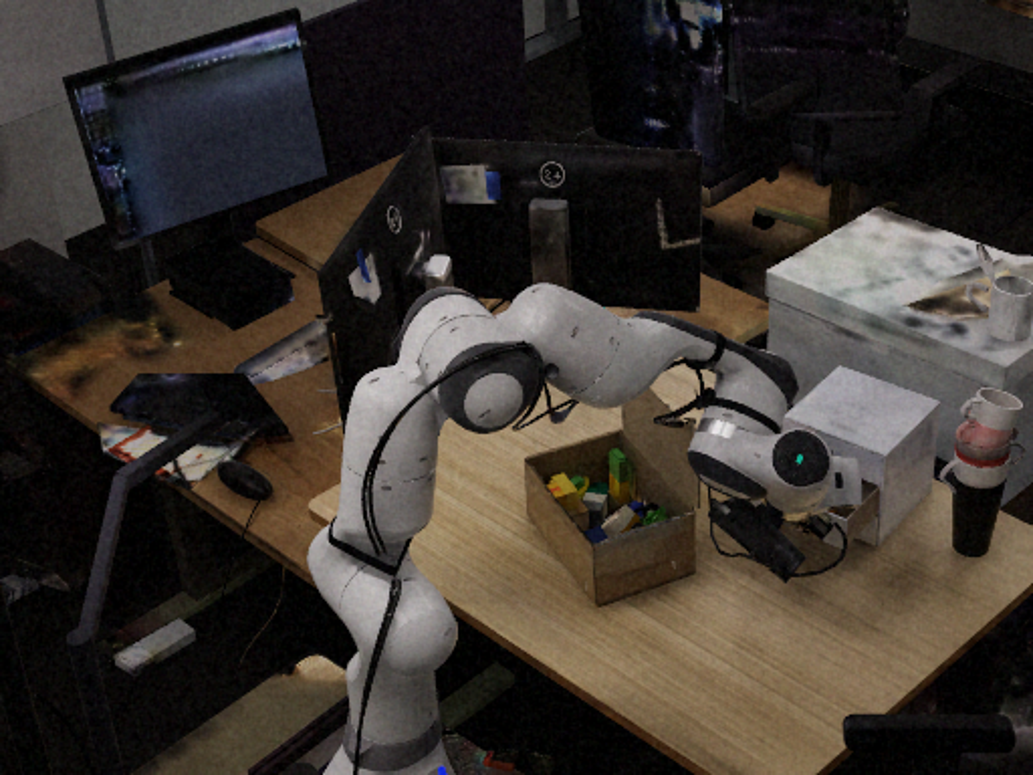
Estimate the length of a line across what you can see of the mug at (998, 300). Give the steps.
Physical size ≈ 10.1 cm
Edges: (998, 277), (998, 338)
Size in the image = 338 − 277 = 61 px
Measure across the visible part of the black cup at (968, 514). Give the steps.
Physical size ≈ 5.9 cm
Edges: (952, 513), (996, 518)
Size in the image = √((996 − 952)² + (518 − 513)²) = 44 px
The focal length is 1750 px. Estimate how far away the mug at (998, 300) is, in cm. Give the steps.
Distance = focal length × physical size / size in the image = 1750 × 10.1 / 61 = 289.8 cm
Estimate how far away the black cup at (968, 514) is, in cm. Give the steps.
Distance = focal length × physical size / size in the image = 1750 × 5.9 / 44 = 234.7 cm
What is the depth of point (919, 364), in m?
2.909
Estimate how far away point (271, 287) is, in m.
3.519
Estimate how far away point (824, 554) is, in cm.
249.3
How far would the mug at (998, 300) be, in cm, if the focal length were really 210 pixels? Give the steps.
Distance = focal length × physical size / size in the image = 210 × 10.1 / 61 = 34.8 cm
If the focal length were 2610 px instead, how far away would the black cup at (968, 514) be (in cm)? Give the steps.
Distance = focal length × physical size / size in the image = 2610 × 5.9 / 44 = 350.0 cm
